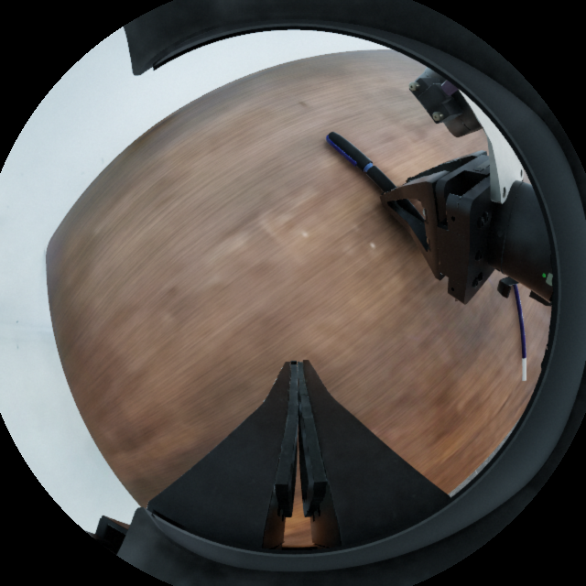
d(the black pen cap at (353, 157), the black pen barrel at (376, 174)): 1.1 inches.
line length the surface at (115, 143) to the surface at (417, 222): 15.9 inches.
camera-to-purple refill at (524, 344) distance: 5.1 inches.
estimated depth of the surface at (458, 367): 5.5 inches.
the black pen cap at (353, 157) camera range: 6.5 inches.
